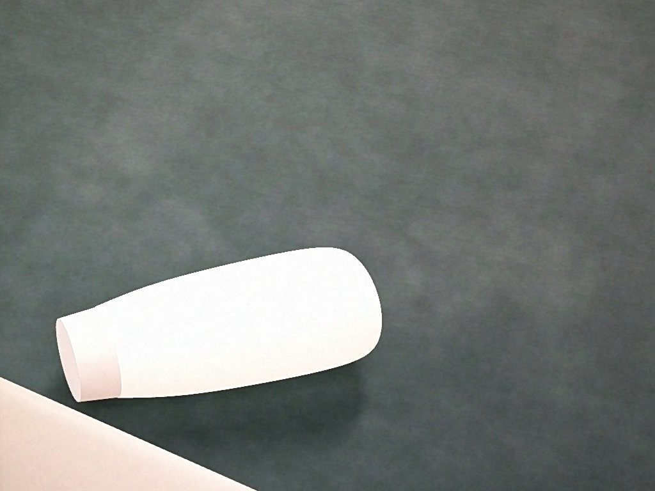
In camera coordinates, the spot at pixel <190, 369> has a depth of 60.6 cm.
The camera's distance to the spot at pixel <536, 351> comes out to 65.9 cm.
The real-world distance between the spot at pixel <567, 399> and the spot at pixel <288, 239> is approximately 12.0 cm.
The spot at pixel <288, 239> is at a depth of 70.3 cm.
